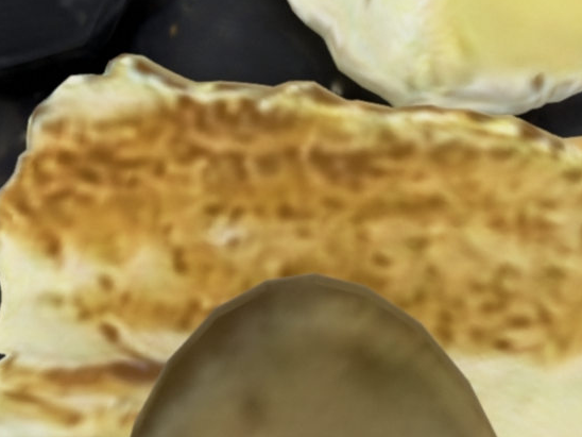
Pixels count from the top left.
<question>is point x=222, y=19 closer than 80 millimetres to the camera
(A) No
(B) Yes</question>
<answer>A</answer>
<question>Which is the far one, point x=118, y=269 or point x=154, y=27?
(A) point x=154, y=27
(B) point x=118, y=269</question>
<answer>A</answer>
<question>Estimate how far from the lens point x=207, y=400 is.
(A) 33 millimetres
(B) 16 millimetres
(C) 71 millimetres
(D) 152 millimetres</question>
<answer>C</answer>
